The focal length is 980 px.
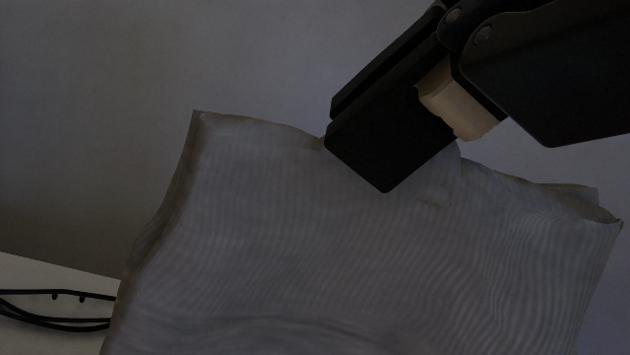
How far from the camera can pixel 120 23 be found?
37.81 inches

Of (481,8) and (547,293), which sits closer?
(481,8)

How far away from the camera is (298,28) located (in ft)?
3.110

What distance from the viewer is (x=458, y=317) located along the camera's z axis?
0.883 feet

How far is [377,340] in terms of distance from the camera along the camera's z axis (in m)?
0.289

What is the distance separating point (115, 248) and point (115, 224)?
29mm

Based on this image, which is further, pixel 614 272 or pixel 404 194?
pixel 614 272

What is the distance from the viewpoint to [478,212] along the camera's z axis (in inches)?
9.78

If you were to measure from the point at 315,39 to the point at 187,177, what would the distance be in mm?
706

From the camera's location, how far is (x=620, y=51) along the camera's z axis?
16.2 centimetres

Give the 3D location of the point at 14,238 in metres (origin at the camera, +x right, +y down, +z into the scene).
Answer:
(-0.327, 0.066, 1.066)

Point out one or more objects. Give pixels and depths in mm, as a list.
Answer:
- folded black spectacles (29,317): 763 mm

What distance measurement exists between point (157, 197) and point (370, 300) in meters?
0.776

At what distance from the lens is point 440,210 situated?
0.251m

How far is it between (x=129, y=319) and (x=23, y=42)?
0.750 m

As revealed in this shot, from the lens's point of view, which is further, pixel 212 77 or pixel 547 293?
pixel 212 77

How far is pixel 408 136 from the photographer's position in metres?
0.228

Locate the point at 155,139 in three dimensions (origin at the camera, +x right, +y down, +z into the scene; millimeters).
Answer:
(-164, -39, 1006)
